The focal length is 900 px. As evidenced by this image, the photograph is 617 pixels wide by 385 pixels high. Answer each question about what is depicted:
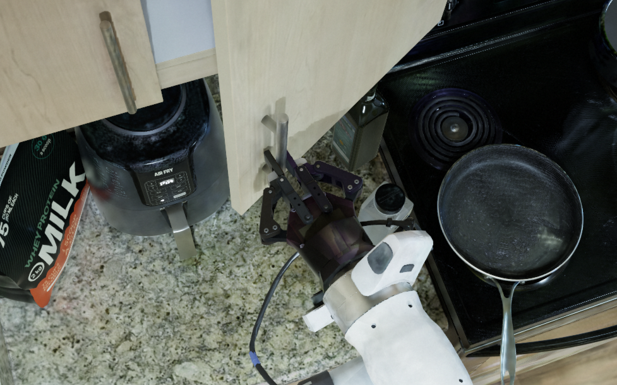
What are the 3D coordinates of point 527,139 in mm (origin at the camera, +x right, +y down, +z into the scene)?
(438, -107, 1796)

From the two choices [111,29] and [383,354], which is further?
[111,29]

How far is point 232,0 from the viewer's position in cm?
69.9

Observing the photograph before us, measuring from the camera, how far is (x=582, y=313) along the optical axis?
1.74 m

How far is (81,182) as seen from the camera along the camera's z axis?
64.85 inches

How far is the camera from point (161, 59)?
1.14 meters

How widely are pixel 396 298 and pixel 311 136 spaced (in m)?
0.32

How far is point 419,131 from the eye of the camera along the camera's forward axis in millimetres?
1780

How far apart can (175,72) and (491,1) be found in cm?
75.9

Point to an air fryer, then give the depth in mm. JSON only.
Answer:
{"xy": [139, 223], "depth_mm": 1640}

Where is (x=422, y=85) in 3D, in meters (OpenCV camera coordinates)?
(0.232, -0.219, 1.830)

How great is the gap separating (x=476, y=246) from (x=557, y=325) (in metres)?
0.25

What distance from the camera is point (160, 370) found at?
164.6cm

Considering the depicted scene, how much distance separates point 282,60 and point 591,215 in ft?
3.45

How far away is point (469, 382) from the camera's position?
0.88m

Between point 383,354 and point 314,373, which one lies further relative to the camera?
point 314,373

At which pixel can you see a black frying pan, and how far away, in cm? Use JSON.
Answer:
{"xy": [480, 211], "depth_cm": 171.9}

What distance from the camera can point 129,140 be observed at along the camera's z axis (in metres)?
1.46

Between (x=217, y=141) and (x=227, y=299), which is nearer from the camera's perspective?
(x=217, y=141)
